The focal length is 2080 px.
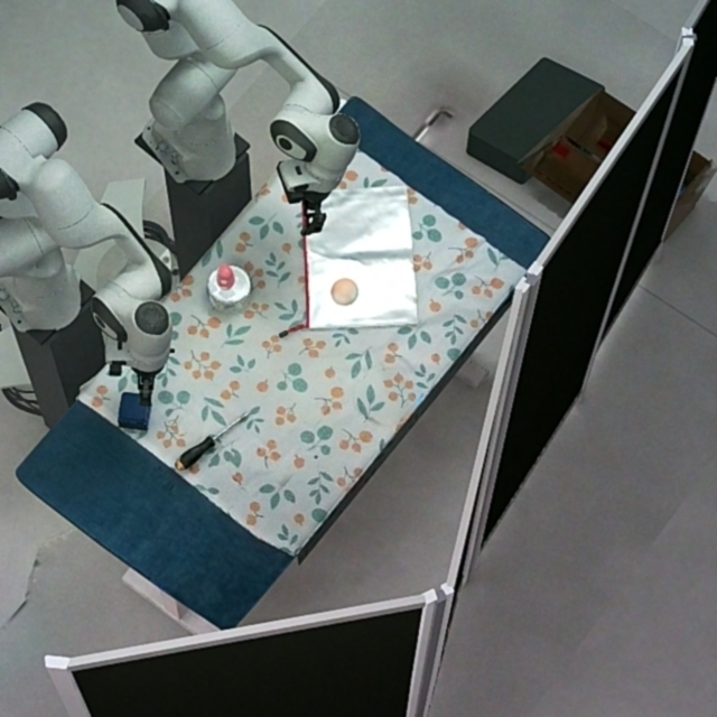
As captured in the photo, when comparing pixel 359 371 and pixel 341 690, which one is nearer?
pixel 341 690

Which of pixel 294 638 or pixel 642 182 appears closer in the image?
pixel 294 638

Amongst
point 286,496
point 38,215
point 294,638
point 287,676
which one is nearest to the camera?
point 294,638

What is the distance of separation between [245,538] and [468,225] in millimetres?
886

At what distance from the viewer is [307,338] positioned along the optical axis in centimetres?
456.6

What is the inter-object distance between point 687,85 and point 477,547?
50.60 inches

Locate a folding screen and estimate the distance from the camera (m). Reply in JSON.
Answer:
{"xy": [595, 254], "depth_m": 4.075}

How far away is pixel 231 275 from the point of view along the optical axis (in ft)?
14.737

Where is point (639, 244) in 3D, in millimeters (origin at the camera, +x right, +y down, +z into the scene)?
(664, -269, 4915)

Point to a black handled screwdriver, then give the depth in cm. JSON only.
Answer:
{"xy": [186, 456], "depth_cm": 441.8}

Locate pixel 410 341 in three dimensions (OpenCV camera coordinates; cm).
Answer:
(11.5, -3.8, 456.8)

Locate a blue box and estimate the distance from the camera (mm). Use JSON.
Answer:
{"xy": [129, 407], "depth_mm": 4430}

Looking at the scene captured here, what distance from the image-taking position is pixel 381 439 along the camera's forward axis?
14.686 ft

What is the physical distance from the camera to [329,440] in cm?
447.3

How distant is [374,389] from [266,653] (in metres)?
1.203

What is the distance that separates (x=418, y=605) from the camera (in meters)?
3.301

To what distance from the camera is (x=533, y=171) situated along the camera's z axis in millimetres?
5415

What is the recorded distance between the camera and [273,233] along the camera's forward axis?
4.665 m

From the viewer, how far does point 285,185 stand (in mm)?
4306

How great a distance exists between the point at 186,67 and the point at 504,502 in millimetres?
1354
